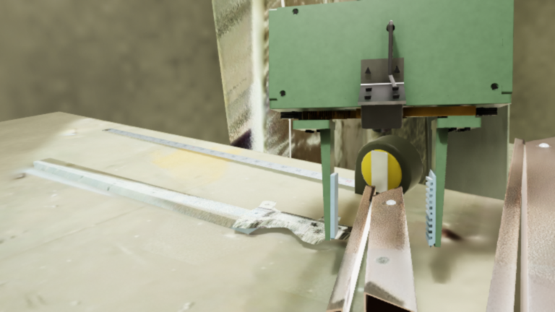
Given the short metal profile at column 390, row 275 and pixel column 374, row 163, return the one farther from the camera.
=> Pixel column 374, row 163.
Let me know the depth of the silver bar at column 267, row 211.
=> ~38.7 centimetres.
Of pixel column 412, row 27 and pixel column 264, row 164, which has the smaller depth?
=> Pixel column 412, row 27.
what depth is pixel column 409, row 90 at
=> ~26.3 centimetres.
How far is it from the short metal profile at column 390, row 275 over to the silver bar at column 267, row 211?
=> ~15.5 centimetres.
